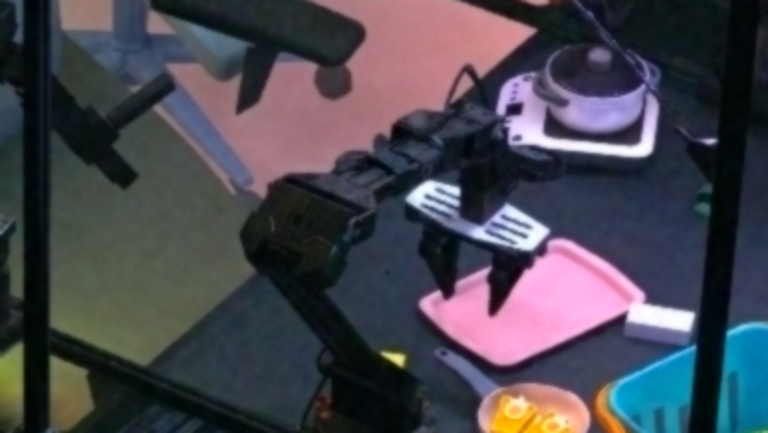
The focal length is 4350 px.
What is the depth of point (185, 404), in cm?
456.7
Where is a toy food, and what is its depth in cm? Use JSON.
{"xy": [520, 414], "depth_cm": 456.4}
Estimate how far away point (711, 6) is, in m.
5.289
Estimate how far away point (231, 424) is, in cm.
454.6
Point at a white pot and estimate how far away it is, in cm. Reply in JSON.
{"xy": [626, 114], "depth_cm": 497.4}
